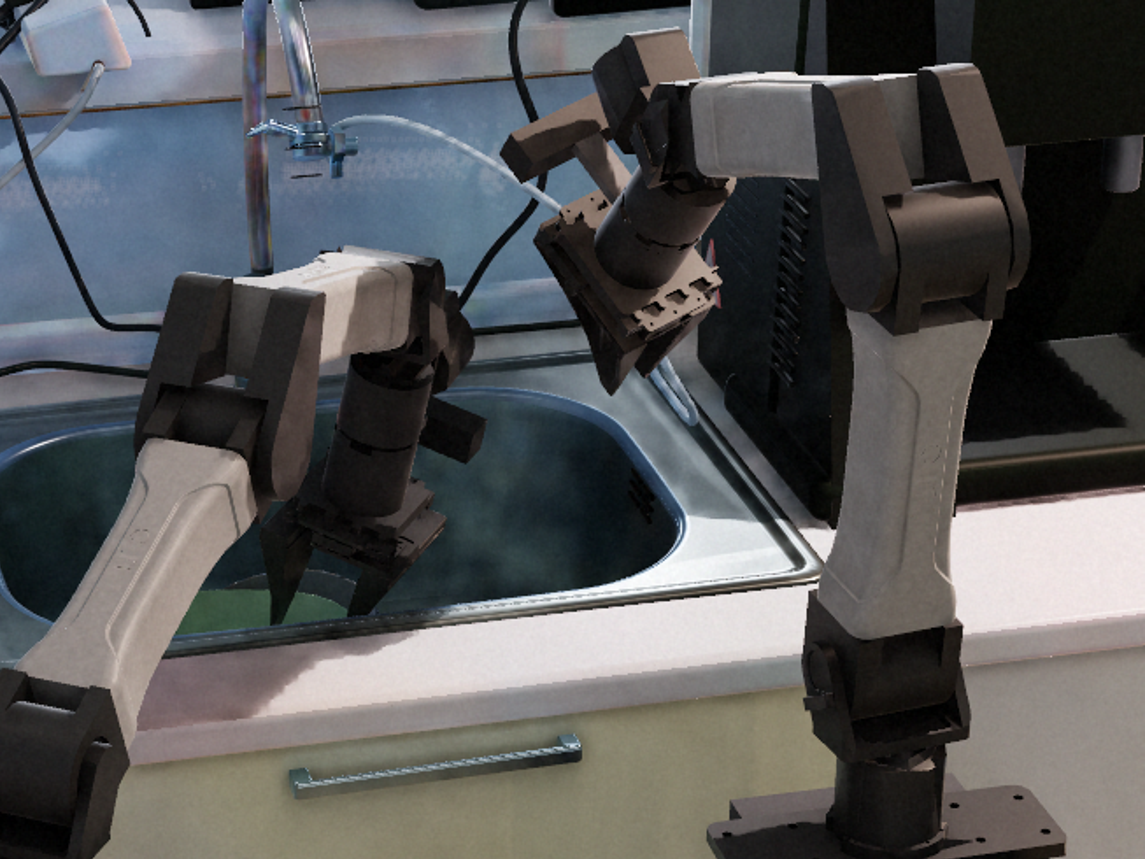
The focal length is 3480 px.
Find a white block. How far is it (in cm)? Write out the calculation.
Pixel: (72, 34)
Edge pixels: (23, 40), (118, 32)
Span in pixels = sqrt((118 - 23)**2 + (40 - 32)**2) = 95 px
Physical span ~ 7.0 cm
Distance = focal length * physical span / span in pixels = 3480 * 7.0 / 95 = 256.4 cm
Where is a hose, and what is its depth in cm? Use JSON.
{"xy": [370, 118], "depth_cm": 238.7}
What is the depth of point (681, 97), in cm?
206.2
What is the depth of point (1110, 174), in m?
2.490
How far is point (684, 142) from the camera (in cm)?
205.3
